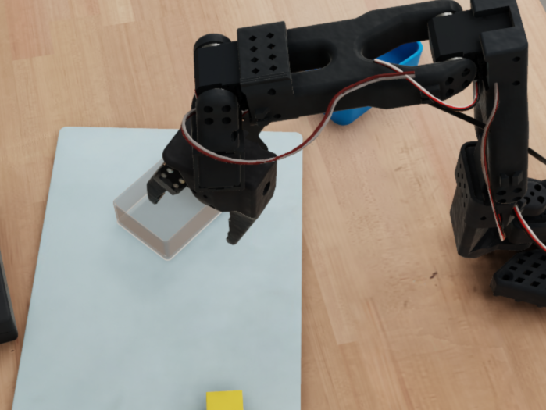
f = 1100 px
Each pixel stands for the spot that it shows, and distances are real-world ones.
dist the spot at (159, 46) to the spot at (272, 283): 26 cm.
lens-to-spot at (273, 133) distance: 89 cm.
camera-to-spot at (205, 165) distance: 64 cm.
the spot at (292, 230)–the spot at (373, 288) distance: 8 cm.
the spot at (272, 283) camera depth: 81 cm.
